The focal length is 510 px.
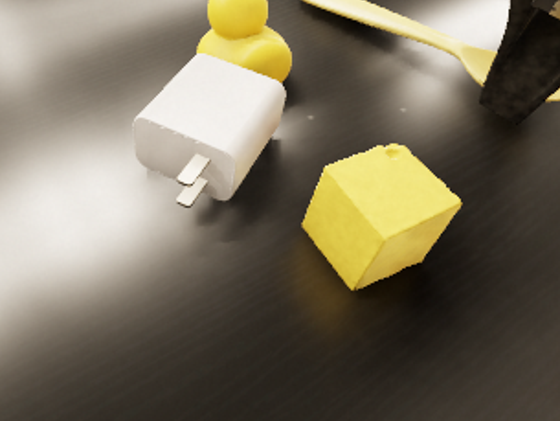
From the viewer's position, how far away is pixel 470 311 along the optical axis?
19.8cm

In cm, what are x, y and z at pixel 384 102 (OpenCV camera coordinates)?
(5.1, -5.5, 26.9)

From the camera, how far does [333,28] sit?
0.306m

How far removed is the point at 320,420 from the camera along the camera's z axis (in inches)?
6.32

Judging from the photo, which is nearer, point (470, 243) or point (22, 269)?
point (22, 269)

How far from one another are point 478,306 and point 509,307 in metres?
0.012

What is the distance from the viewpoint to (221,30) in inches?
9.60

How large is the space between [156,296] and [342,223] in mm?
71

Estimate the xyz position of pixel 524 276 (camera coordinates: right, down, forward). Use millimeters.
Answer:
(93, 26, 213)

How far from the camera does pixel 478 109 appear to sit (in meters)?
0.278

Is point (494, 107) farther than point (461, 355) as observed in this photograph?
Yes

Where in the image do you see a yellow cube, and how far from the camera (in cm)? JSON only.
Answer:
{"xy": [395, 228], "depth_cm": 16.9}

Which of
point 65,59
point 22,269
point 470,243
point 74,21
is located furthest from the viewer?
point 74,21

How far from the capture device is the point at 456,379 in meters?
0.179

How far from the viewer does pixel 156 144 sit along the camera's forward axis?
198mm

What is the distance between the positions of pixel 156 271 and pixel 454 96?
186 mm

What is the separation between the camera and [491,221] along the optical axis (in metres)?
0.229

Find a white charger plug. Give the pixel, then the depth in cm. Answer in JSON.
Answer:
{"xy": [215, 147], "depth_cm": 18.7}

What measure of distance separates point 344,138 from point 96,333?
145mm
